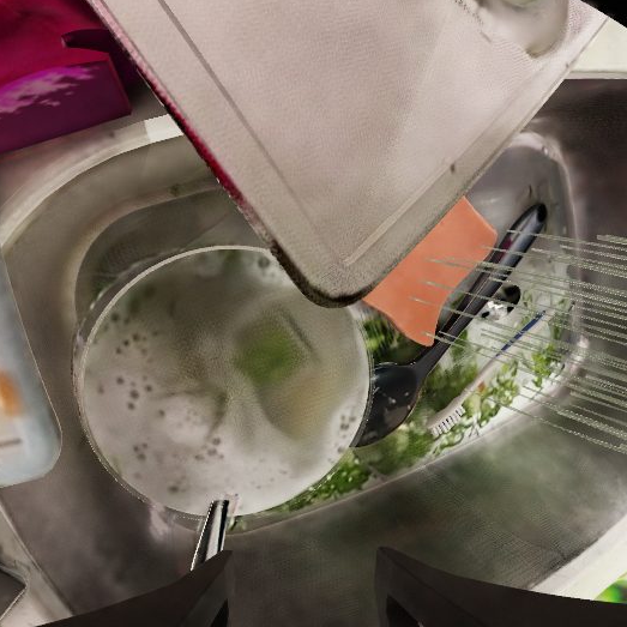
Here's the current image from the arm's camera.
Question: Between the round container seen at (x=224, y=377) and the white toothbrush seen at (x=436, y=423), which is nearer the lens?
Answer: The round container is closer.

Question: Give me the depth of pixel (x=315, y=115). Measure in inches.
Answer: The camera is 3.6 in from pixel (x=315, y=115).

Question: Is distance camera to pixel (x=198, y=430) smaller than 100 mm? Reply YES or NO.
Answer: NO.

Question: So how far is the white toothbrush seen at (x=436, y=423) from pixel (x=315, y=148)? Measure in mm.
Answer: 309 mm

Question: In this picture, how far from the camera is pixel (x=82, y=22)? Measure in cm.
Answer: 5.8 cm, roughly.

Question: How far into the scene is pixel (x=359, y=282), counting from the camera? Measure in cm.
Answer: 11.5 cm from the camera.

